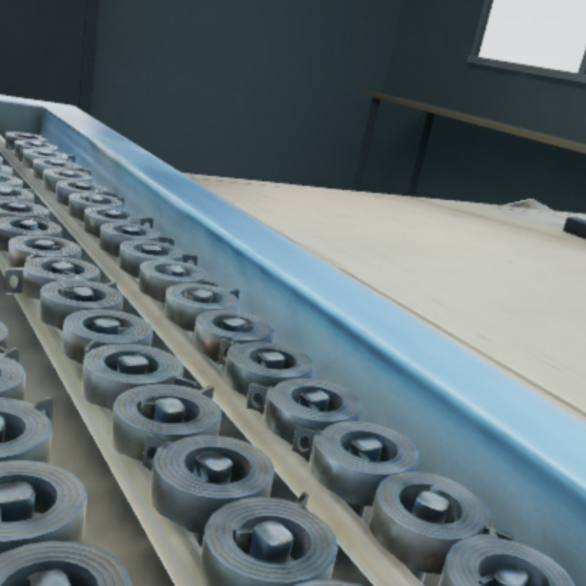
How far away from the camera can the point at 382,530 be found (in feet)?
0.404

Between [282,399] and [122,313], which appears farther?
[122,313]

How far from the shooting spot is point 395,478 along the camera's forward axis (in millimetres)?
133

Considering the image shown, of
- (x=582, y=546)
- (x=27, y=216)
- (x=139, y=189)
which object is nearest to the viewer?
(x=582, y=546)

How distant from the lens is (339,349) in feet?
0.614

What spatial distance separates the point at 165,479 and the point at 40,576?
30 millimetres

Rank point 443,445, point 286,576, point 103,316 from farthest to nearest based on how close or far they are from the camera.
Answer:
point 103,316, point 443,445, point 286,576

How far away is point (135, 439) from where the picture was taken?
0.135 metres

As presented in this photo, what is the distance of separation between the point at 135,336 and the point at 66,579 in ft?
0.285

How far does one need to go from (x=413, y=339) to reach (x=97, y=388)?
0.255 feet

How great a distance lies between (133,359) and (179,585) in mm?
62

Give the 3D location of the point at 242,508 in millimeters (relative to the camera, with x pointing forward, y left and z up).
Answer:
(116, 8, -36)

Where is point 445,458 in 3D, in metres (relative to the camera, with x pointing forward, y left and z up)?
(0.152, -0.034, -0.037)

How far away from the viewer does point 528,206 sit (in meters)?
0.902

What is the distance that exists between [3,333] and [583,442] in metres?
0.129

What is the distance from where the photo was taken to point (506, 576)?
10.9cm

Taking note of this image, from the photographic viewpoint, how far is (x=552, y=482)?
0.128 metres

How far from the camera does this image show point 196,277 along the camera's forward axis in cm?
22.6

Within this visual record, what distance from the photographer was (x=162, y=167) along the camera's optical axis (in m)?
0.335

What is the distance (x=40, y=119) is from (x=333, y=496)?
1.261 ft

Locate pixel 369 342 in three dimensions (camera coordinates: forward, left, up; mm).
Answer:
(176, -19, -12)

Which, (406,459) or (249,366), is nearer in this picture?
(406,459)
